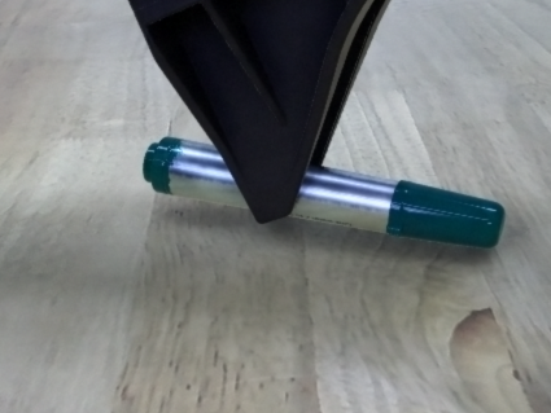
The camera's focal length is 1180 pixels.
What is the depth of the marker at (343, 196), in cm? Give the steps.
Physical span ≈ 1.8 cm
Opposite edges: (338, 225), (348, 171)
Span in pixels = √((348 - 338)² + (225 - 171)²) = 55 px
Distance = focal length × physical span / span in pixels = 1180 × 1.8 / 55 = 38.6 cm
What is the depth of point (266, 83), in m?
0.358
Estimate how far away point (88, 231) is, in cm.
39.9
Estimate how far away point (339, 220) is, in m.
0.377
